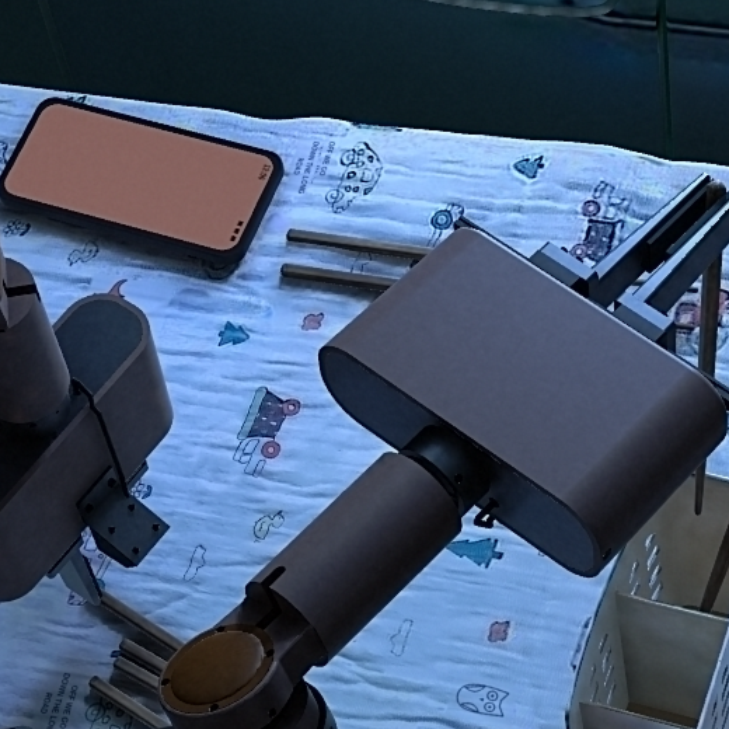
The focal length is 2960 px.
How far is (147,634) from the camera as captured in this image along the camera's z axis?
161.0 cm

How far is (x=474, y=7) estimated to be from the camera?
1.973 m

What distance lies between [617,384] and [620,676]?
15.08 inches

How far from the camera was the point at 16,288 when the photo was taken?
1.370 meters

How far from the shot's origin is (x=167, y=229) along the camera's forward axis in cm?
174.6

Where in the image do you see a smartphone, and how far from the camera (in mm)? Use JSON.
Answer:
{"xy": [100, 185], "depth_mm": 1769}

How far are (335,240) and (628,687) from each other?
34.4 centimetres

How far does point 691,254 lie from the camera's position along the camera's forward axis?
121.6 cm

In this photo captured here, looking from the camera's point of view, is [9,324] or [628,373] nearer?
[628,373]

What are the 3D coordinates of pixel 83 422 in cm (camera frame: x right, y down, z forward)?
(-13.8, 2.8, 144.6)

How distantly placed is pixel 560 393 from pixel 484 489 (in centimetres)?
4.8

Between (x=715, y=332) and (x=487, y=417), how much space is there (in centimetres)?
18.6

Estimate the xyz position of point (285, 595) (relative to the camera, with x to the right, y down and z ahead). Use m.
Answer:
(-0.030, 0.087, 1.121)

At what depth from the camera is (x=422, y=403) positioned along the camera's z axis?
45.89 inches

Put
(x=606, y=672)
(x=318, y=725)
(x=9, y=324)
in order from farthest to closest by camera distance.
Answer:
(x=606, y=672)
(x=9, y=324)
(x=318, y=725)

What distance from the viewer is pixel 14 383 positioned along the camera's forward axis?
1.392 metres

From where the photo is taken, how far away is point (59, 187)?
1.772 m
